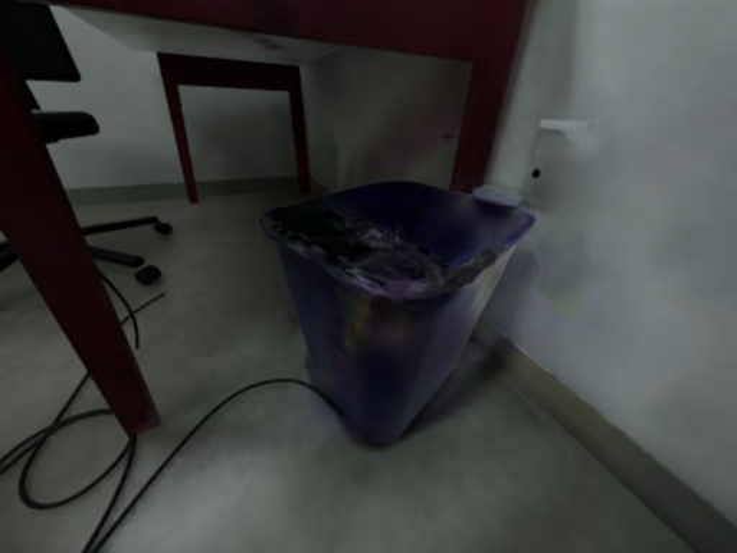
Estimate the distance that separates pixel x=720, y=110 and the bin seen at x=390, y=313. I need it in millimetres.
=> 432
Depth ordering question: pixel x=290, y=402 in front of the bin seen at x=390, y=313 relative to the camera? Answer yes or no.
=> no
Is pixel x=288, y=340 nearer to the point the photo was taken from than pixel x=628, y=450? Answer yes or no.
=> no
